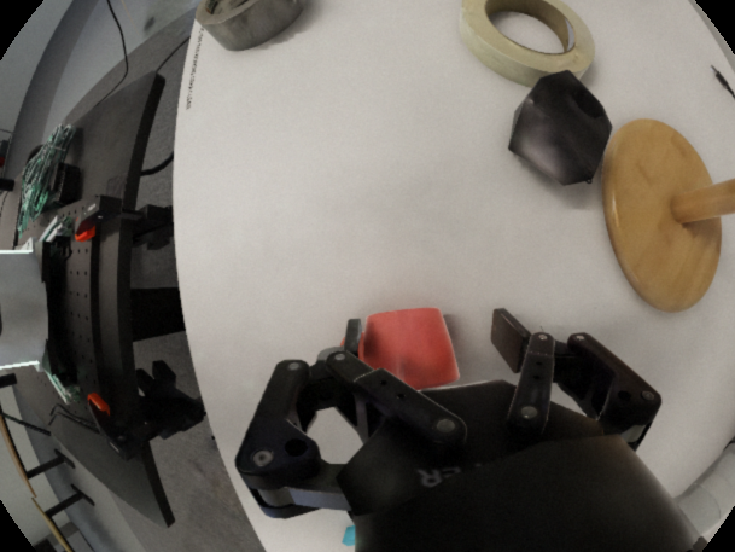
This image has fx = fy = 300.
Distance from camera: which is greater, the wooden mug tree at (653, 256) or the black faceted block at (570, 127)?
The wooden mug tree
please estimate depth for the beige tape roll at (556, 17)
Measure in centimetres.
14.7 centimetres
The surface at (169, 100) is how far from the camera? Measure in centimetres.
111.2 centimetres
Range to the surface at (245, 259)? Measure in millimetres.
213 millimetres
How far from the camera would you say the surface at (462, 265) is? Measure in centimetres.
18.6 centimetres
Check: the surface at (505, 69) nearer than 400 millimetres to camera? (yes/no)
Yes
